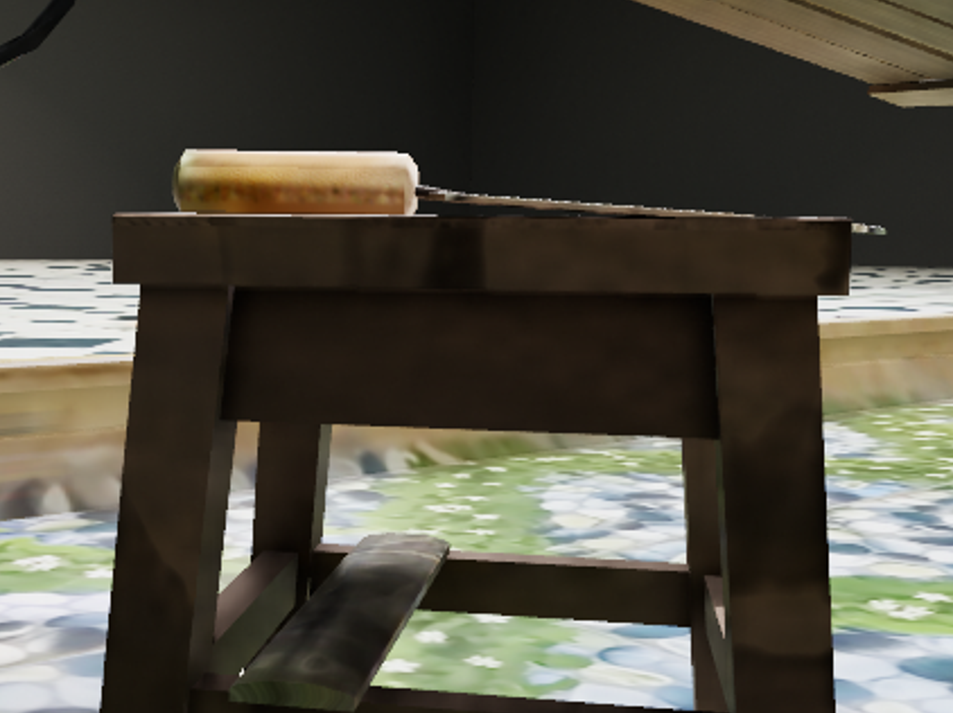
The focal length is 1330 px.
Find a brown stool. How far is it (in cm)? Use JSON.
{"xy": [450, 355], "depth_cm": 45.2}
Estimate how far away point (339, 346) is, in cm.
46.0
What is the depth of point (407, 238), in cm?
43.7
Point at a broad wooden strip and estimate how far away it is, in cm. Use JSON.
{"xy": [344, 650], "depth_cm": 49.3}
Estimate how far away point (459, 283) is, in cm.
43.6
